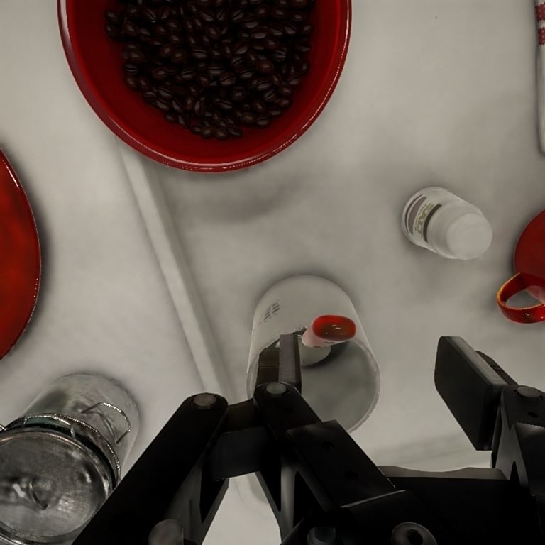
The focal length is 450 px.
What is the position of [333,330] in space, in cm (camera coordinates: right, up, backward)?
(2.5, -2.3, -18.0)

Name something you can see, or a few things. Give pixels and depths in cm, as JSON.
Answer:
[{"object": "silver canister", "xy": [116, 422], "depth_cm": 34.6}, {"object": "red utensil", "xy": [331, 328], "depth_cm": 18.0}, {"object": "metal cookware", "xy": [26, 433], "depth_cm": 29.1}, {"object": "white container", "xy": [443, 220], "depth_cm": 27.6}]

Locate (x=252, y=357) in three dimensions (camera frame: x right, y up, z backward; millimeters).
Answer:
(-12, -51, -269)

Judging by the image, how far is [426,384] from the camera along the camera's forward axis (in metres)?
0.377

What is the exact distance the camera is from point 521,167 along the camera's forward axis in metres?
0.324

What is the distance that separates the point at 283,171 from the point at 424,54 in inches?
4.81

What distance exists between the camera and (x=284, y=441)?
0.315 feet

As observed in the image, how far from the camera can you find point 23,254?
32.6 centimetres

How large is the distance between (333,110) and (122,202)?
6.68 inches

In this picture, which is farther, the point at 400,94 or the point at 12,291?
the point at 12,291

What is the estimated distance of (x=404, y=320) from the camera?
1.180ft

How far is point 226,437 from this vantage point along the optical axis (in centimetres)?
11.0

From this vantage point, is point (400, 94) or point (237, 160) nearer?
point (237, 160)

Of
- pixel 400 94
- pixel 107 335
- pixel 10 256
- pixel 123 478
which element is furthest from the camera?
pixel 107 335

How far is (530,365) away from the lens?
371 millimetres

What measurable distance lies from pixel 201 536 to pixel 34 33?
33.3cm

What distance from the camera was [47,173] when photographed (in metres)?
0.330

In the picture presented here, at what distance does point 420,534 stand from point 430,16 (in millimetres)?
321
